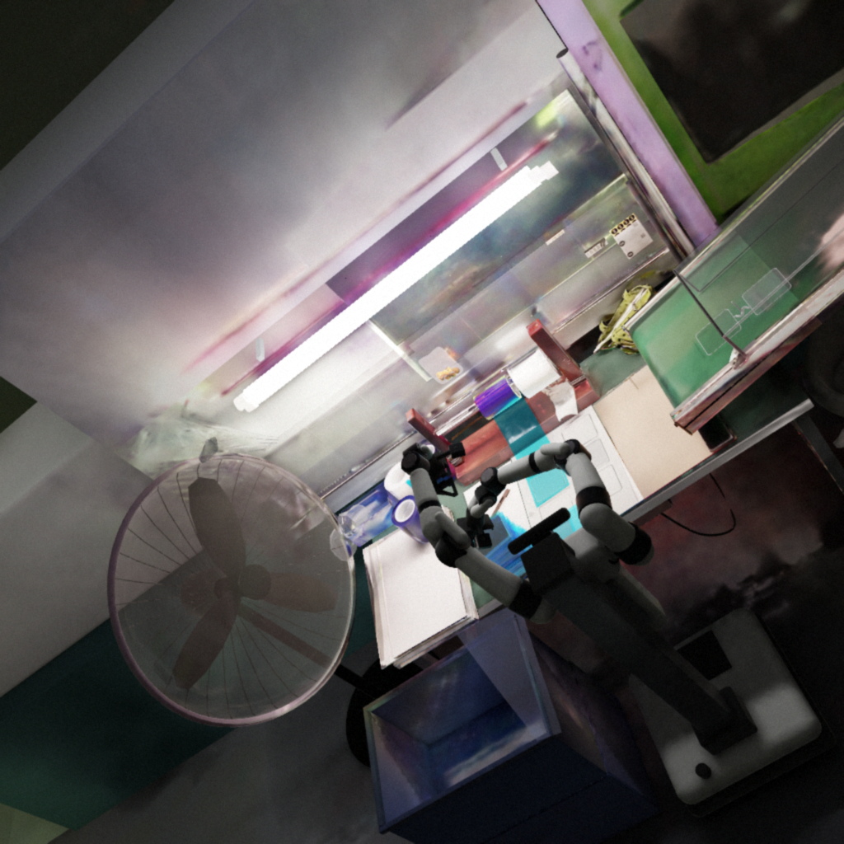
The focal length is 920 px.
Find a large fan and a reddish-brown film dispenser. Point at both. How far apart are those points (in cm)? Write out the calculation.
Large fan: pixel (245, 541), depth: about 304.3 cm
Reddish-brown film dispenser: pixel (537, 414), depth: about 308.0 cm
Difference across the image: about 106.3 cm
Depth difference = 308.0 - 304.3 = 3.7 cm
Distance = sqrt(difference across the image^2 + depth difference^2) = sqrt(106.3^2 + 3.7^2) = 106.4 cm
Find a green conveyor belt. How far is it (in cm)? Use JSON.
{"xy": [677, 356], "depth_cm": 267.4}
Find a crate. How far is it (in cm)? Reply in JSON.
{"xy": [554, 823], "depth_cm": 287.1}
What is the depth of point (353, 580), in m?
3.411
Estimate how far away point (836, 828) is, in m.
2.597
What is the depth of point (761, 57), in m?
2.748
